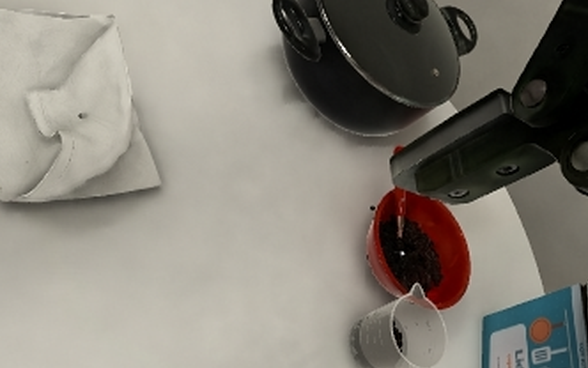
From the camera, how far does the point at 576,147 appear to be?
9.3 cm

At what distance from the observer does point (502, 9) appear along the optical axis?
1.02 m

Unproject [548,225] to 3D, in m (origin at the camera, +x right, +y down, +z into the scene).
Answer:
(0.541, 0.089, 1.090)

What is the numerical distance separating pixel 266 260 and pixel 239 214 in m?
0.06

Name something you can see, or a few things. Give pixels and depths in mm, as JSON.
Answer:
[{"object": "white towel", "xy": [41, 85], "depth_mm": 531}, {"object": "black pot", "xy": [335, 84], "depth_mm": 668}]

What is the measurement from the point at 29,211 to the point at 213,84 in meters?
0.26

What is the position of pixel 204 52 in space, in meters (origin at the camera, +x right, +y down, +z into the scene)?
(-0.104, -0.155, 0.670)

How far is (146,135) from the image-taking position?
0.58m

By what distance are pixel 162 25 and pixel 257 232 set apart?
0.27 m

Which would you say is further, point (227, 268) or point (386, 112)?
point (386, 112)

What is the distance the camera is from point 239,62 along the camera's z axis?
694 millimetres

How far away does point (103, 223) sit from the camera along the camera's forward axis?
0.52 meters

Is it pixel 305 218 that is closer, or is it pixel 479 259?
pixel 305 218

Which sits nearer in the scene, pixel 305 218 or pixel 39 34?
pixel 39 34

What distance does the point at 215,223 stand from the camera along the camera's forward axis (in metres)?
0.58

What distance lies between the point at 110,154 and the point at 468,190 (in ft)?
1.36

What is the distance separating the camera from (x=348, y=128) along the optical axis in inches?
28.45

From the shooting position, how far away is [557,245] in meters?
1.09
